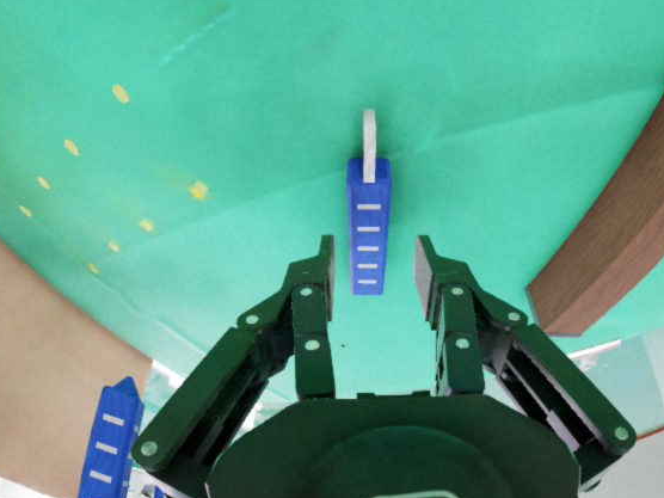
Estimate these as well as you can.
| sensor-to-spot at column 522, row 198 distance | 18.5 centimeters |
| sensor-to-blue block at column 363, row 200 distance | 16.8 centimeters |
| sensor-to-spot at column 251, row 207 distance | 20.4 centimeters |
